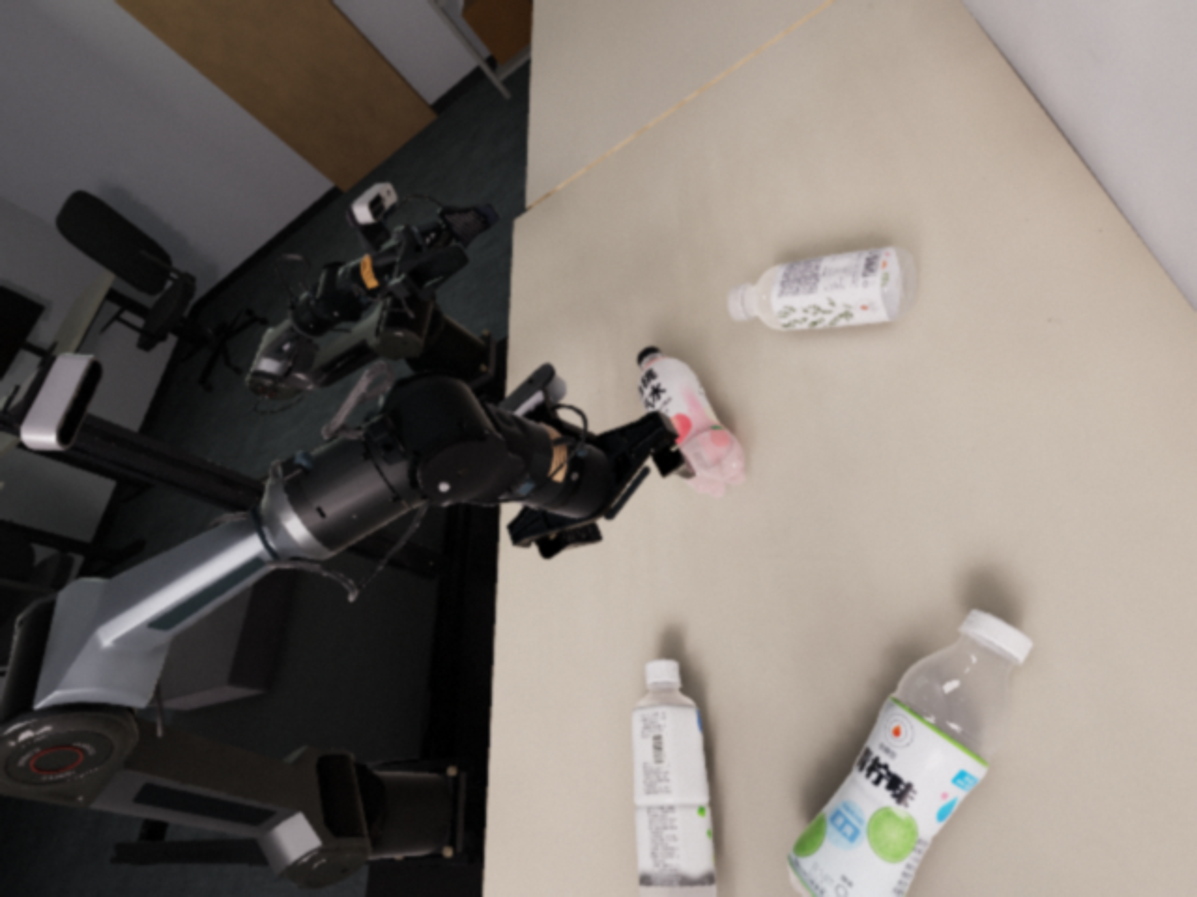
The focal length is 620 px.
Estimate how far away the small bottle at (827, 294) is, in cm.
62.0
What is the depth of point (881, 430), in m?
0.570
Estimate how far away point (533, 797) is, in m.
0.615
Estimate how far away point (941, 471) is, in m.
0.525
